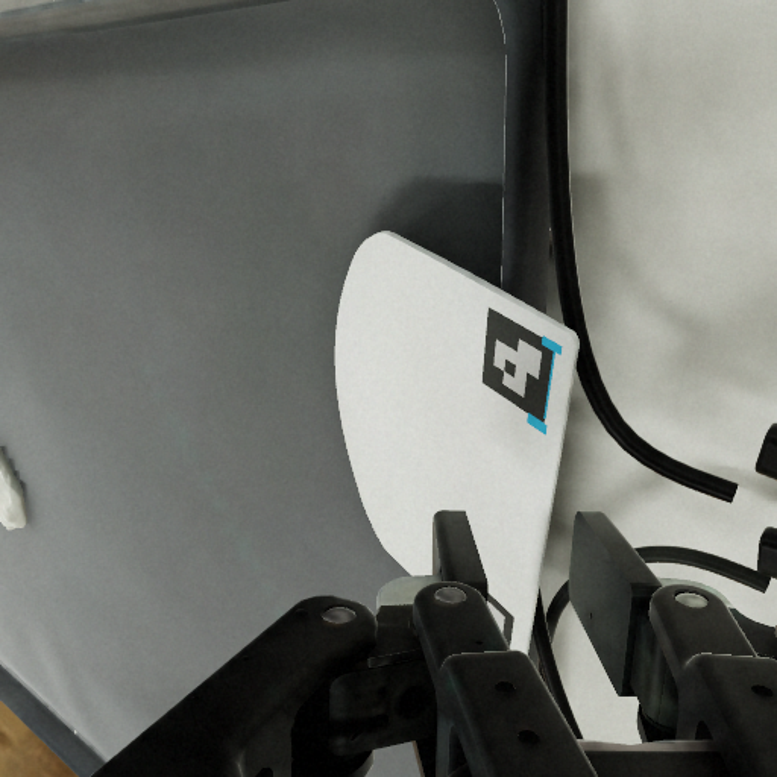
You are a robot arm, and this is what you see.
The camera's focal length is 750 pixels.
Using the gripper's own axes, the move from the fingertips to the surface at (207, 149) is 3.4 inches left, 3.7 inches up and 4.0 inches forward.
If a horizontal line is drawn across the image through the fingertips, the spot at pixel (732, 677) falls below it.
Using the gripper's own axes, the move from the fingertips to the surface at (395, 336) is 1.0 inches left, 1.6 inches up and 1.9 inches forward.
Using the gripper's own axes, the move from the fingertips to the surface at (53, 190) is 6.6 inches left, 3.2 inches up and 6.9 inches forward.
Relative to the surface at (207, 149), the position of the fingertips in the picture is lower.
